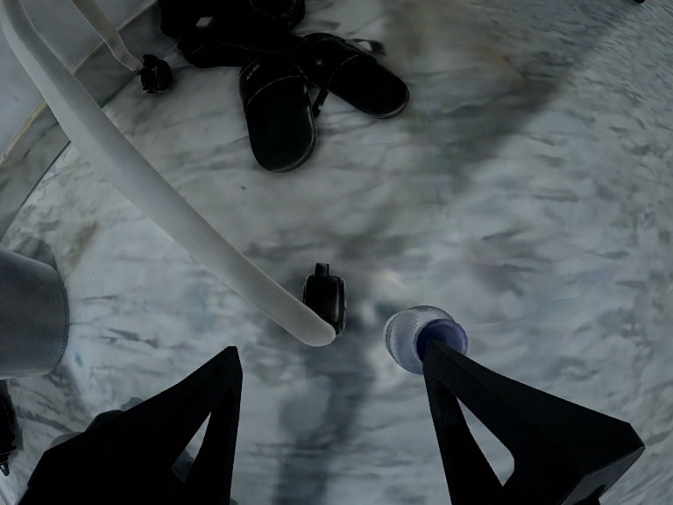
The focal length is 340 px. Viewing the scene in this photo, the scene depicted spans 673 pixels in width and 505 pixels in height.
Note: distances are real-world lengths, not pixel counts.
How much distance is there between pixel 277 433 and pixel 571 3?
108.4 centimetres

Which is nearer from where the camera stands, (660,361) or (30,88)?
(660,361)

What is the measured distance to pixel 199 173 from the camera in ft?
1.606

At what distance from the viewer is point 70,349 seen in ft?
1.476

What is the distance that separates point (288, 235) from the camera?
1.486 ft

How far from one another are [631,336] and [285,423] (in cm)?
53.5

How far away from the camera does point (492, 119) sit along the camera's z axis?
46.4 centimetres

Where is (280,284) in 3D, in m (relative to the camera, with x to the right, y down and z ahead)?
(-0.074, 0.042, 0.440)

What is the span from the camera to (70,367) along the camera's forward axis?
0.443 meters

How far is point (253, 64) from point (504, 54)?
1.467 ft

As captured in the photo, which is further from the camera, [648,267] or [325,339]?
[648,267]

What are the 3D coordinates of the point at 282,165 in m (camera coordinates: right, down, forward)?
(-0.076, -0.123, 0.459)

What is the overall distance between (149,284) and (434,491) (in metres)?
0.508

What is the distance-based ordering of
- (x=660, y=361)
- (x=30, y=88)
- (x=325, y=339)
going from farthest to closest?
(x=30, y=88) > (x=660, y=361) > (x=325, y=339)

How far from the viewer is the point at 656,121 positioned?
17.20 inches

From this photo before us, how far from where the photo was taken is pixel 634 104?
0.449m

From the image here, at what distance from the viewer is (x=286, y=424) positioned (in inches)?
15.70
